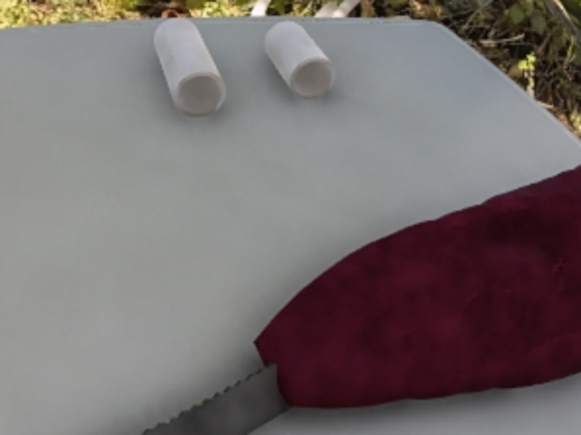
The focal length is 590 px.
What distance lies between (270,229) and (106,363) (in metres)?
0.064

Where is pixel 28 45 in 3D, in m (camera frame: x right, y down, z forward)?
(-0.114, -0.076, 0.235)

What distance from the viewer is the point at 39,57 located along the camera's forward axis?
0.229 meters

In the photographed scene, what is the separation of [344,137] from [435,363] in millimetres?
105

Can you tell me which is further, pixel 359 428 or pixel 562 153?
pixel 562 153

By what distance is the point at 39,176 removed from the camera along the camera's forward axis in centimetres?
17.3

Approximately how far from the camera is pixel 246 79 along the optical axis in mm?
238

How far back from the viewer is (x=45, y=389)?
0.395 ft

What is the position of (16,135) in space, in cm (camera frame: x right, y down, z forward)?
(-9.3, -2.8, 18.6)

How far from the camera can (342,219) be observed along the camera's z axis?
0.182 meters

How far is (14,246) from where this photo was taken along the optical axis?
0.490ft

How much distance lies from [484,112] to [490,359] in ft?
0.475

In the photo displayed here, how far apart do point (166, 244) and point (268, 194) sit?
3.9 cm

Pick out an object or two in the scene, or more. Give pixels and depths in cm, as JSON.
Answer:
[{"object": "short white pipe segment", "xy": [190, 92], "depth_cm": 22.1}, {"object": "cloth-wrapped hacksaw blade", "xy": [533, 291], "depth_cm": 14.4}]

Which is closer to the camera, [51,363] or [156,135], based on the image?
[51,363]

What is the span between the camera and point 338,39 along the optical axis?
28.3 cm

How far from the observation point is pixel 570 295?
148 millimetres

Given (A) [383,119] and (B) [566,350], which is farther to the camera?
(A) [383,119]
